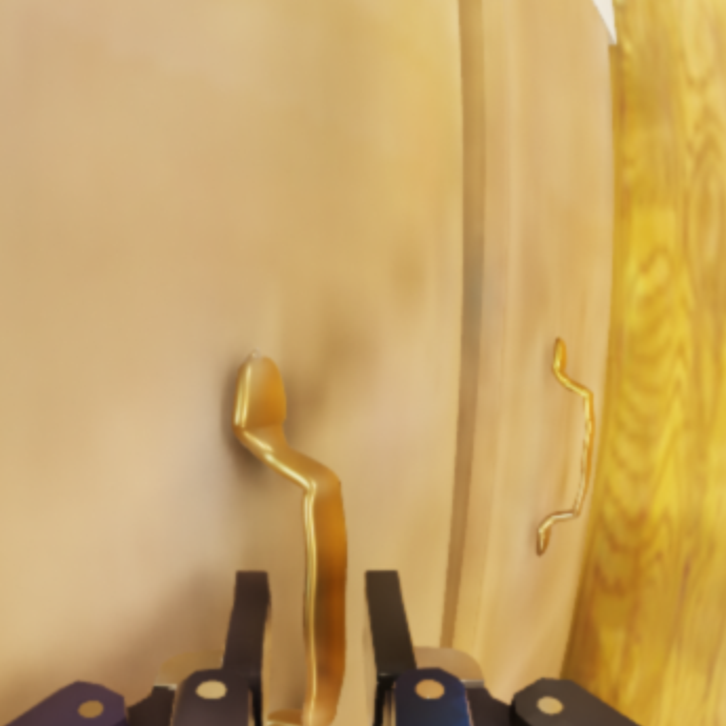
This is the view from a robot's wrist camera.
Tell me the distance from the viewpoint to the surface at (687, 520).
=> 24.9 in.
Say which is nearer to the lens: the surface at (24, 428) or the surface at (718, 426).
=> The surface at (24, 428).
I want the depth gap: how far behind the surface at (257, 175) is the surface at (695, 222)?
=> 18.4 in.
